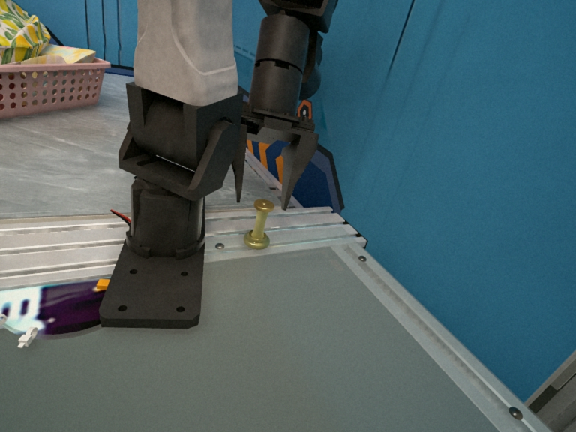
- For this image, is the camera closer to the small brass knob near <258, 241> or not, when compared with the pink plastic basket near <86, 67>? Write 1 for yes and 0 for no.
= 1
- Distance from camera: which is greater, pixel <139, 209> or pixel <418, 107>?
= pixel <418, 107>
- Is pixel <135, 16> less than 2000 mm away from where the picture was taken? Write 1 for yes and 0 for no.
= 1
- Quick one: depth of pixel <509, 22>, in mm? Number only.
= 277
